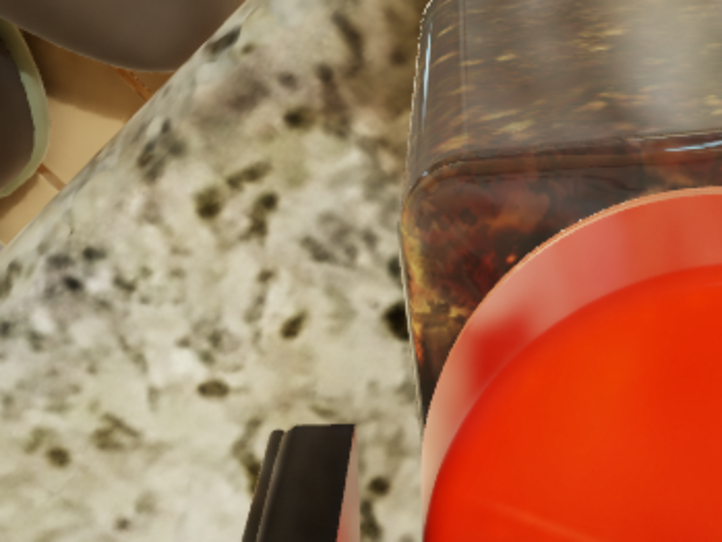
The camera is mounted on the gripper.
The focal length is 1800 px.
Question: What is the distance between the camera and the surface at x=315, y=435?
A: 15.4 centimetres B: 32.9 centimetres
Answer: A

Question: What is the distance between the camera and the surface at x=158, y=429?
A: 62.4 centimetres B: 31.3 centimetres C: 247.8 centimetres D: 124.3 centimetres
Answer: B

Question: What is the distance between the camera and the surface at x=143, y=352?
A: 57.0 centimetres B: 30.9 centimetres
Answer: B

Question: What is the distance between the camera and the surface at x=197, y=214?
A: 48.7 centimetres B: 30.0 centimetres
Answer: B

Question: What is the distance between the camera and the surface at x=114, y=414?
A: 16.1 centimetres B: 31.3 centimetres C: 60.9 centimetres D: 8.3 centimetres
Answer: B

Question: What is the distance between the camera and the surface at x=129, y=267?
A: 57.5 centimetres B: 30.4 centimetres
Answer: B

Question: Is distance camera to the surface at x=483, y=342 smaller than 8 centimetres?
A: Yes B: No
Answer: B

